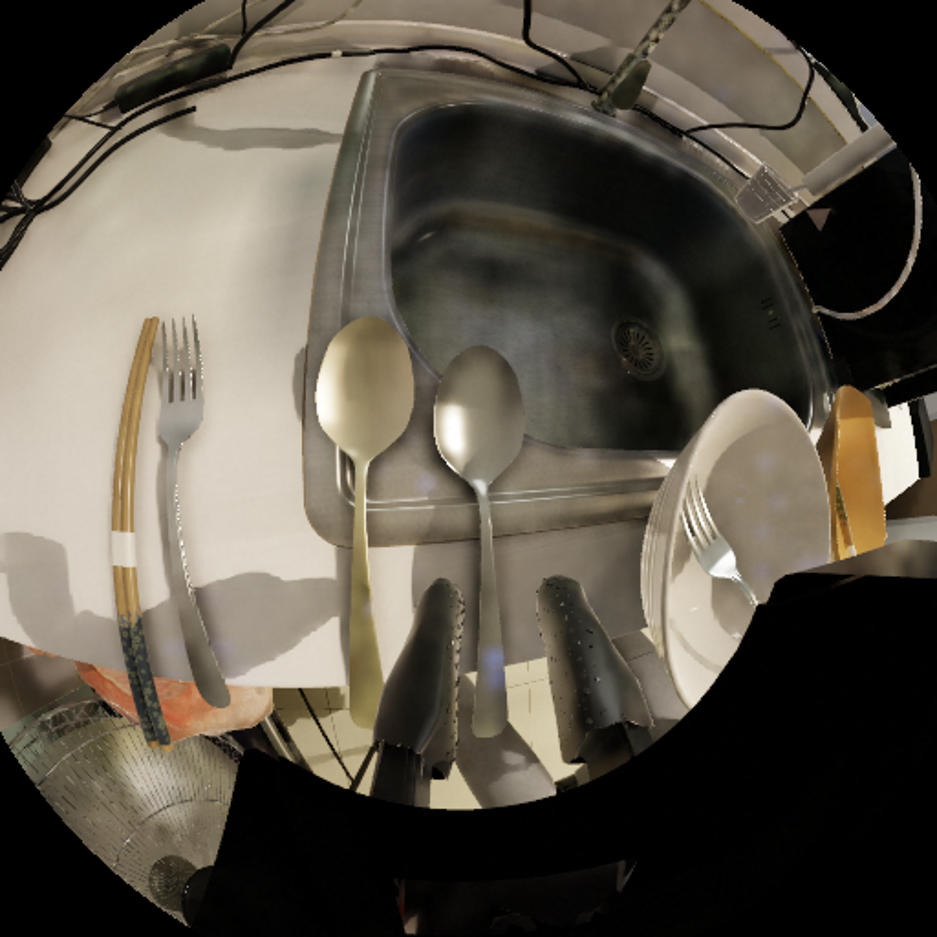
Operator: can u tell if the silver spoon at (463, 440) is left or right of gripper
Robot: Left
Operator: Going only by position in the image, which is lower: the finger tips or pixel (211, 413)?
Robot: The finger tips
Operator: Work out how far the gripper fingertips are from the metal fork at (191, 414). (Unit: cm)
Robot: 15.8 cm
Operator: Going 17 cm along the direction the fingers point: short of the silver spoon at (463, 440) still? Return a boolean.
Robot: False
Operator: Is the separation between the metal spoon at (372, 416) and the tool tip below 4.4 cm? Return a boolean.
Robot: False
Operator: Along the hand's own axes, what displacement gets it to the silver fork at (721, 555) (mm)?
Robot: Right by 136 mm; down by 41 mm; forward by 49 mm
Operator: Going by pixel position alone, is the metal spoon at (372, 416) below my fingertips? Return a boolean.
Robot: False
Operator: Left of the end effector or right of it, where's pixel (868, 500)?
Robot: Right
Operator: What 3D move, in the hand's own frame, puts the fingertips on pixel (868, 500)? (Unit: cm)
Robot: Right by 42.5 cm; down by 5.3 cm; forward by 10.7 cm
